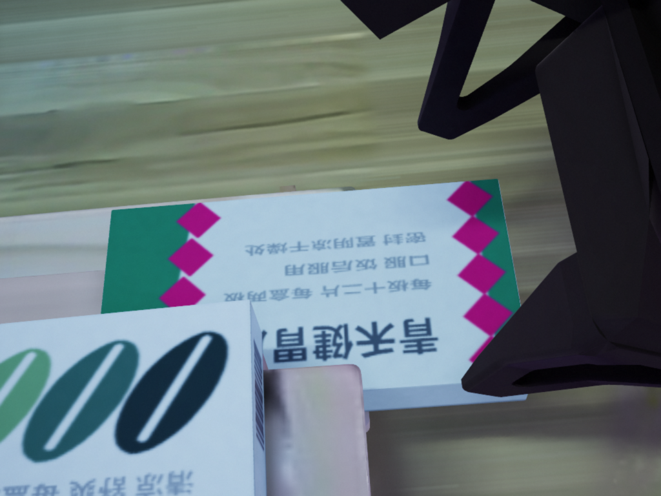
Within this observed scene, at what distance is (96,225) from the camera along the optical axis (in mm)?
390

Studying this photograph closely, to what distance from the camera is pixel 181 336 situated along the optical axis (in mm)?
203

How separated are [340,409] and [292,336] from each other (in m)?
0.059

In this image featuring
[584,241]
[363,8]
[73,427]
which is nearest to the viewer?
[363,8]

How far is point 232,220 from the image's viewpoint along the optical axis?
0.290 m

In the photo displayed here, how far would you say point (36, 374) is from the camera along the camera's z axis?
0.657 ft

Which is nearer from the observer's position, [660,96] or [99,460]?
[660,96]

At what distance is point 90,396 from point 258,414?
0.039 meters

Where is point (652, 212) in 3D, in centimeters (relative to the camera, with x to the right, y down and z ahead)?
(6.3, -0.7, 16.6)

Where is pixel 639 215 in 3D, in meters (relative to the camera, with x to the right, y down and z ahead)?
(0.059, -0.006, 0.163)

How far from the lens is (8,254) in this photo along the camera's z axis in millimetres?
386

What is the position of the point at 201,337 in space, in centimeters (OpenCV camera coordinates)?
(-3.1, 2.1, 20.2)

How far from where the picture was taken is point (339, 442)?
20.7cm

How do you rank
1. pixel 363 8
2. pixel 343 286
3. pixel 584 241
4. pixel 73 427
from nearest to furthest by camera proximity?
pixel 363 8, pixel 584 241, pixel 73 427, pixel 343 286

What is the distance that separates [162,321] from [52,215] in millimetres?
212

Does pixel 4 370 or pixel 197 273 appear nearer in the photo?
pixel 4 370

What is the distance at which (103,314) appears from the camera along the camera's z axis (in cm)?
20.7

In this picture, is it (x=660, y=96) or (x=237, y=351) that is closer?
(x=660, y=96)

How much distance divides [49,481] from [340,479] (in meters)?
0.066

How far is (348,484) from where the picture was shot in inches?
7.92

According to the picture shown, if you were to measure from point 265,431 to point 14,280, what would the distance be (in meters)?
0.144

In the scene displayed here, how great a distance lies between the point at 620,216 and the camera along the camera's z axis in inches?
6.53

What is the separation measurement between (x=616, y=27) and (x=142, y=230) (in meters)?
0.175
